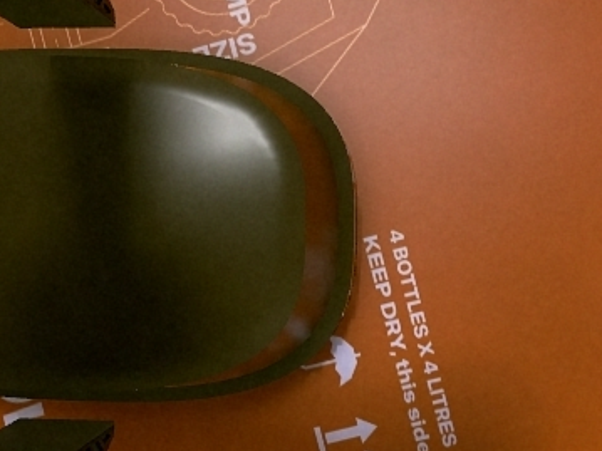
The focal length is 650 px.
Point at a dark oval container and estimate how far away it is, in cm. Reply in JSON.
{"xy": [46, 193], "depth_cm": 19.1}
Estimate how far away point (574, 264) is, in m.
0.240
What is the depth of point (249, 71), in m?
0.227
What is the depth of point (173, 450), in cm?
25.0
